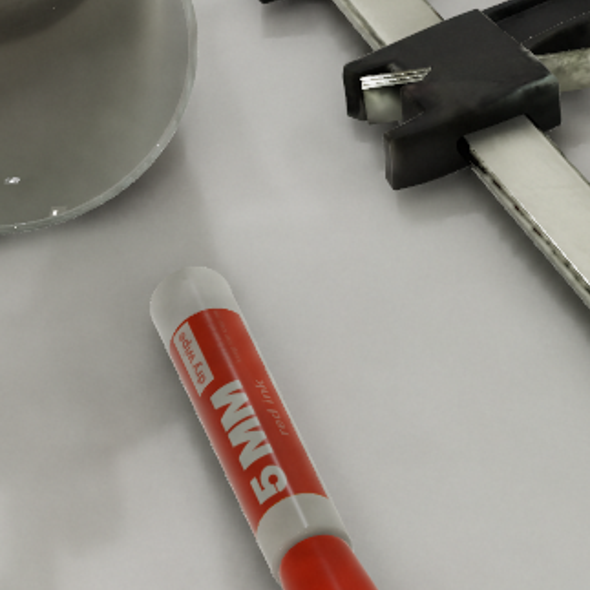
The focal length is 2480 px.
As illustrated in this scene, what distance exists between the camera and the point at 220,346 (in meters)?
0.52

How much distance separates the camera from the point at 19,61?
0.64 meters

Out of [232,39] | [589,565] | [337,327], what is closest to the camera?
[589,565]

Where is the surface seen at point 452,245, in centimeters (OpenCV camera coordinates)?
(3.6, -1.1, 56.7)

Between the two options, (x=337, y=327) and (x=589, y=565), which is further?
(x=337, y=327)

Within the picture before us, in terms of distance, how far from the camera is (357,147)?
60.4cm

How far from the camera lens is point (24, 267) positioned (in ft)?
1.90

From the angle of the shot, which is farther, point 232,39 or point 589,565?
point 232,39

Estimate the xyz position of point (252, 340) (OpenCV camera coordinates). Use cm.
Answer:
(-0.9, 1.0, 52.3)

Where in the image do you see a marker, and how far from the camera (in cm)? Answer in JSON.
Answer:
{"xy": [289, 495], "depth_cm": 47.6}

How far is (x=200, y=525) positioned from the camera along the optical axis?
0.50 meters

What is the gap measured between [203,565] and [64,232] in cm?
12.5

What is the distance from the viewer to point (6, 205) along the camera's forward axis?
0.59 metres

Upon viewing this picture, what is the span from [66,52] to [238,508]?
0.17 meters

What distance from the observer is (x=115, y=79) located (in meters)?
0.61

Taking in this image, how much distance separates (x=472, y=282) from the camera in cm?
55.6

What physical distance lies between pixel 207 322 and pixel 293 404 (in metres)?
0.03

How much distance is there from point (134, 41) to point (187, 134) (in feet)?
0.09
